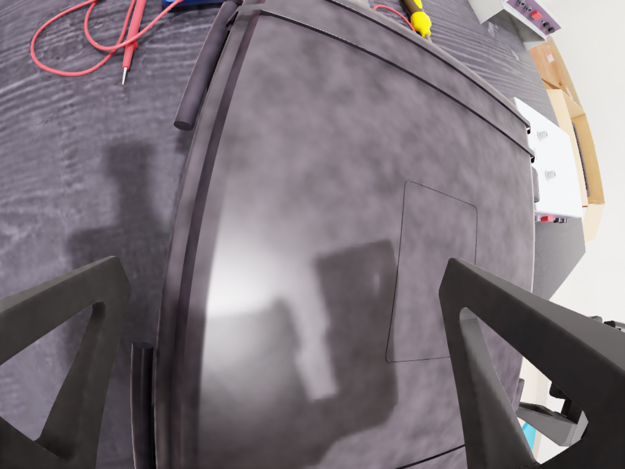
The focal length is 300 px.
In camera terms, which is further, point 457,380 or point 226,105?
point 226,105

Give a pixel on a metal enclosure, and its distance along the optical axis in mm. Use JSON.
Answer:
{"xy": [485, 11], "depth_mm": 371}

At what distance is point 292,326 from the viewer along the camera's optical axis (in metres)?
0.092

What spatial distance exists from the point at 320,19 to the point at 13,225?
9.31 inches

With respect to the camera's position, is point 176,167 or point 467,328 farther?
point 176,167

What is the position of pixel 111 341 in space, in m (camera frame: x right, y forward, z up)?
(-0.060, 0.072, -0.032)

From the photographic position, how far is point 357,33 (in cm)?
11.3

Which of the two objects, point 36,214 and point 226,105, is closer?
point 226,105

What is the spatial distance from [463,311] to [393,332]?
0.040m

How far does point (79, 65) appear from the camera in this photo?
0.535 feet

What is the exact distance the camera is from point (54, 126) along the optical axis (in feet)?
0.512

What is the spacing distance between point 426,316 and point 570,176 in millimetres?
433

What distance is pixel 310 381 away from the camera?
3.63 inches

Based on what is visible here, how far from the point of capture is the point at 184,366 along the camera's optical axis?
79 mm

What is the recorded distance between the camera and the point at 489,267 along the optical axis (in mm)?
133

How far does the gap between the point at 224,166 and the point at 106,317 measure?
5.8 cm

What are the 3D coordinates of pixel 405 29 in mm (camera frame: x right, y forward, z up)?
(49, 127, 108)

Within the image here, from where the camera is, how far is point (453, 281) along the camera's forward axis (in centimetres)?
7.6
